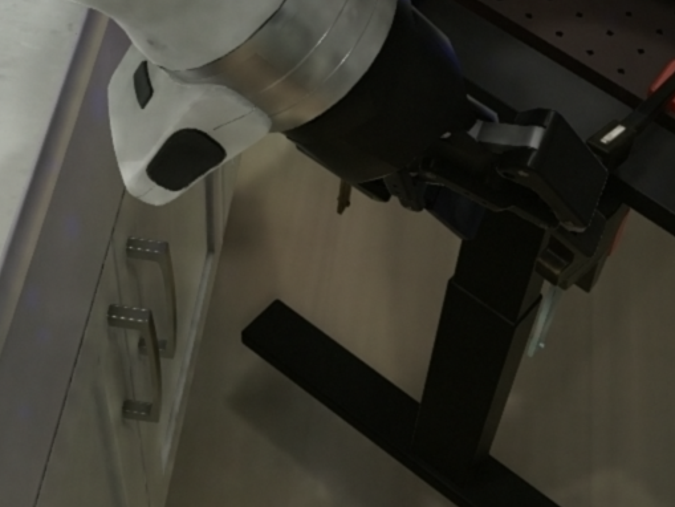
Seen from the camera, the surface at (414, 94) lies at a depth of 47 cm.
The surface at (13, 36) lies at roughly 63 cm from the camera.
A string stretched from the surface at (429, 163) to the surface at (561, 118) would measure 6 cm.
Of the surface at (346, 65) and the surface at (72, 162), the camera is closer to the surface at (346, 65).
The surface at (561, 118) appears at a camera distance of 48 cm.
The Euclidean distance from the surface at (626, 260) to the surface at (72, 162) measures 117 cm.
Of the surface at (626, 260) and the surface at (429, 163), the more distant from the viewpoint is the surface at (626, 260).
